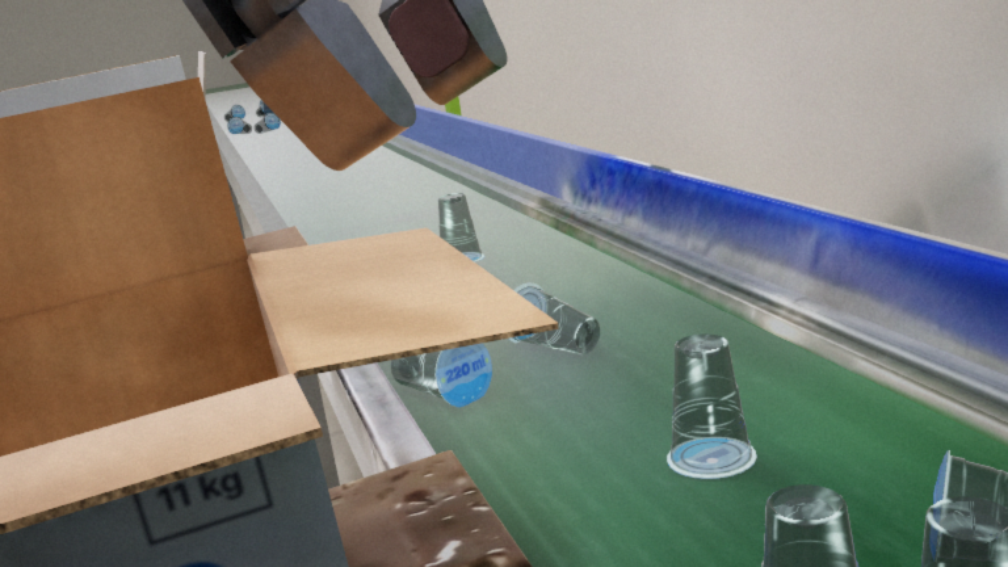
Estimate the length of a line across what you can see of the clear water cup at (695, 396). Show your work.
Actual size ≈ 9.8 cm
Edges: (681, 338), (716, 477)
Size in the image = √((716 − 681)² + (477 − 338)²) = 143 px
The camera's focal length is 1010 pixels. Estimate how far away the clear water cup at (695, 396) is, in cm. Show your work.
Depth = focal length × actual size / size in the image = 1010 × 9.8 / 143 = 69.2 cm
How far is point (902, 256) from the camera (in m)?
0.788
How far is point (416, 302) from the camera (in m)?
0.436
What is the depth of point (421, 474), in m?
0.651
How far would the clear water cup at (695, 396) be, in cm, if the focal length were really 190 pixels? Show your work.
Depth = focal length × actual size / size in the image = 190 × 9.8 / 143 = 13.0 cm
